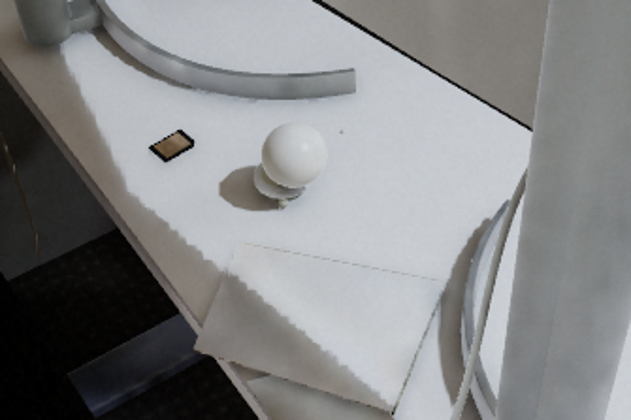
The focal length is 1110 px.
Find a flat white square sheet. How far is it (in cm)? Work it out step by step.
Location: (353, 315)
Edges: (220, 284), (421, 348)
Size in pixels = √((421 - 220)² + (348 - 284)²) = 211 px
Actual size ≈ 15.0 cm
Depth = focal length × actual size / size in pixels = 1110 × 15.0 / 211 = 78.9 cm
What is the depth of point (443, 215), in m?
0.819
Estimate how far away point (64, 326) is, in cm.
182.1
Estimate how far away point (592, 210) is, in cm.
36.1
